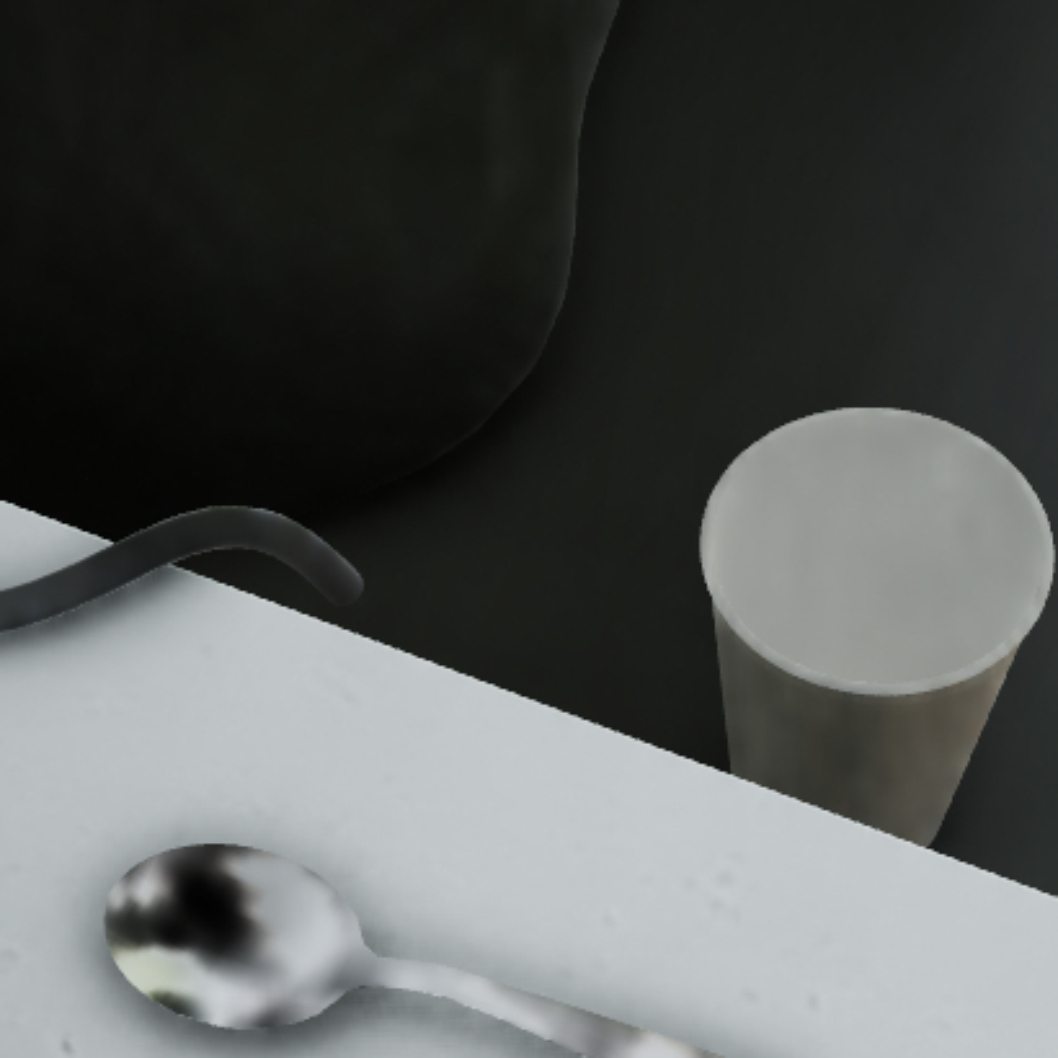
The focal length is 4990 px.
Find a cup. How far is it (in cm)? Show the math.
Pixel: (919, 589)
Opposite edges: (699, 545), (1011, 663)
Apparent size = √((1011 - 699)² + (663 - 545)²) = 334 px
Actual size ≈ 8.4 cm
Depth = focal length · actual size / apparent size = 4990 · 8.4 / 334 = 125.5 cm
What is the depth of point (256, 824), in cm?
91.4
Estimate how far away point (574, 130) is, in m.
1.437
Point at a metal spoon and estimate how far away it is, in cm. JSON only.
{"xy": [187, 922], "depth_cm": 90.0}
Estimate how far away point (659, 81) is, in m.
1.499
